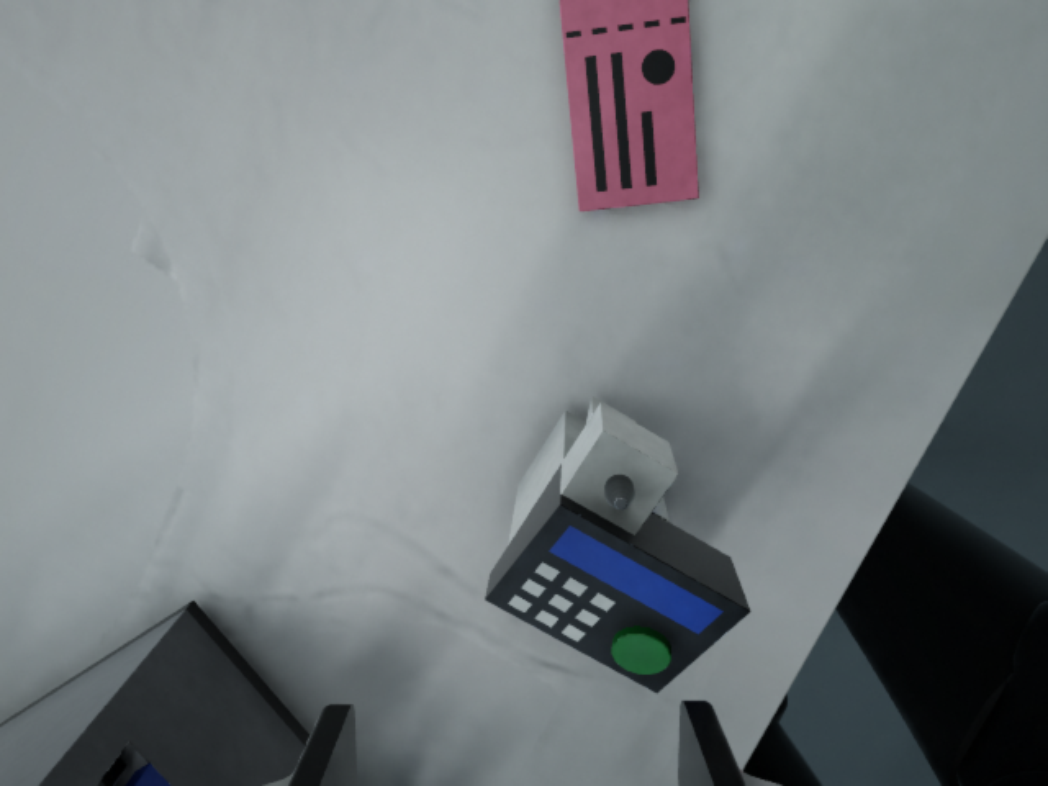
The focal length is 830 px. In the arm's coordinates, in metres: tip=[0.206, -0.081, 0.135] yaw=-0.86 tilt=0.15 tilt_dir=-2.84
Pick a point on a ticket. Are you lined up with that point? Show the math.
Ticket: pixel (650, 123)
Spot straight below the gripper: (536, 537)
Offset right in the picture ~ 0.032 m
Offset up in the picture ~ 0.129 m
Picture right, in the arm's axes = (cos(yaw), sin(yaw)) = (cos(-0.86), sin(-0.86)) = (0.652, -0.758)
Picture up, in the arm's axes = (-sin(yaw), cos(yaw)) = (0.758, 0.652)
Move = offset right * picture right + offset up * picture up = 0.032 * (0.652, -0.758) + 0.129 * (0.758, 0.652) = (0.119, 0.060) m
New position = tip + move = (0.206, -0.081) + (0.119, 0.060) = (0.325, -0.021) m
Distance to move = sqrt(0.119**2 + 0.060**2) = 0.133 m
Lined up (within 0.02 m)? 0.133 >= 0.02, so no
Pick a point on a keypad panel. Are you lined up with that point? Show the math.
Keypad panel: pixel (659, 596)
Spot straight below the gripper: (536, 537)
Offset right in the picture ~ 0.033 m
Offset up in the picture ~ 0.018 m, ignoring height (the point only appears below the landing spot because of the viewpoint)
Picture right, in the arm's axes = (cos(yaw), sin(yaw)) = (cos(-0.86), sin(-0.86)) = (0.652, -0.758)
Picture up, in the arm's axes = (-sin(yaw), cos(yaw)) = (0.758, 0.652)
Move = offset right * picture right + offset up * picture up = 0.033 * (0.652, -0.758) + 0.018 * (0.758, 0.652) = (0.035, -0.013) m
New position = tip + move = (0.206, -0.081) + (0.035, -0.013) = (0.241, -0.094) m
Distance to move = sqrt(0.035**2 + (-0.013)**2) = 0.037 m
Lined up (within 0.02 m)? 0.037 >= 0.02, so no
